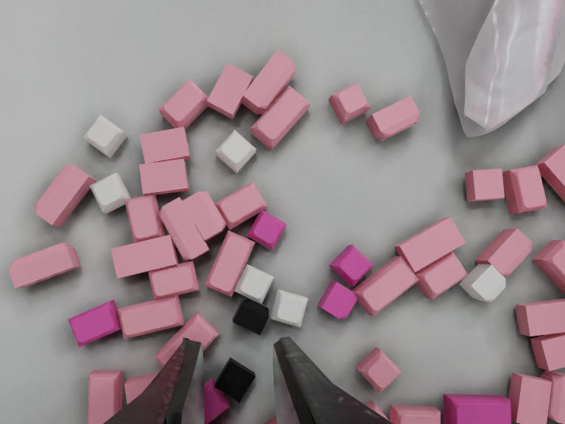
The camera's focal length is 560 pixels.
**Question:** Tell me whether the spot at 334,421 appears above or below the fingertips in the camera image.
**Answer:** below

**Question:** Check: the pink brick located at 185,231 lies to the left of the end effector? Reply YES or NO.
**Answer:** YES

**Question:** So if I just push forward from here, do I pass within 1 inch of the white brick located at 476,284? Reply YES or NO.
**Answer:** NO

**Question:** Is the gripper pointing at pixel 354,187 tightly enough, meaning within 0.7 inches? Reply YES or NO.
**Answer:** NO

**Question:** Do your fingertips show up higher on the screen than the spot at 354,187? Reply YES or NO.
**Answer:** NO

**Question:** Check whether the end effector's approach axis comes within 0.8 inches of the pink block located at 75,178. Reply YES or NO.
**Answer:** NO

